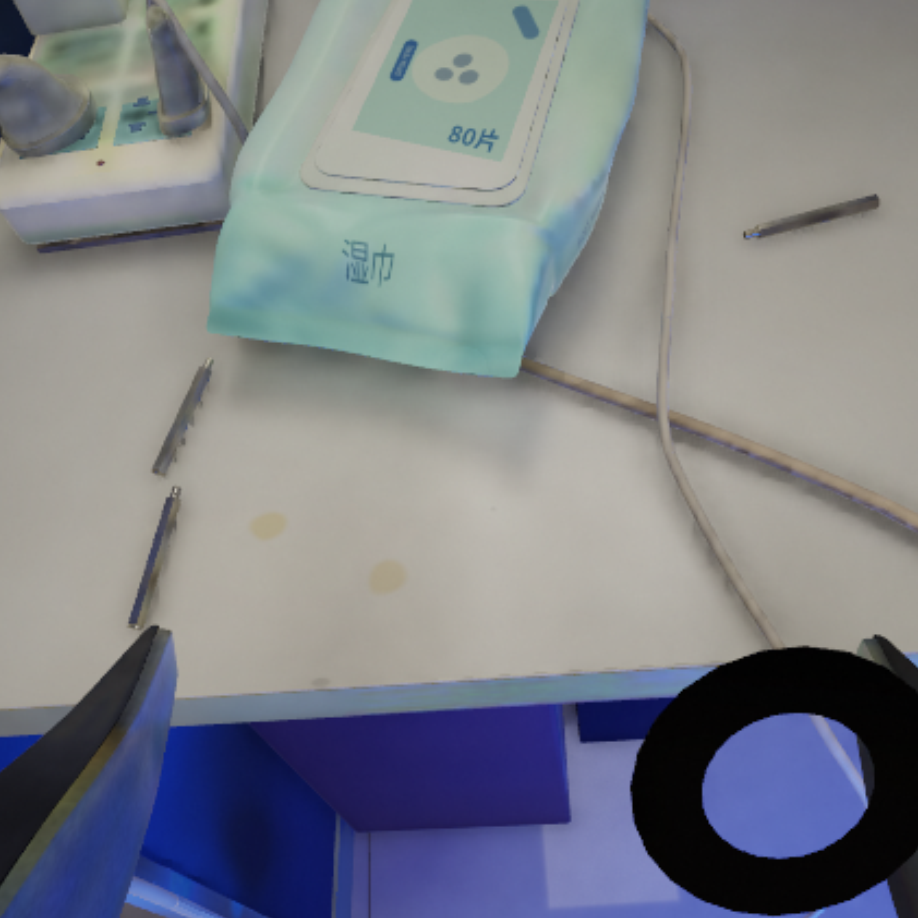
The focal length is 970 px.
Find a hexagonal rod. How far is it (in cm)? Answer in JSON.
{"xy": [192, 400], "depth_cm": 34.2}
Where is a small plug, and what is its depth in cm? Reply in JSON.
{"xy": [186, 110], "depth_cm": 36.6}
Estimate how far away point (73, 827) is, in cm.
9.6
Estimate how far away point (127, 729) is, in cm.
10.6
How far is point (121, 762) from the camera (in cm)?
10.5
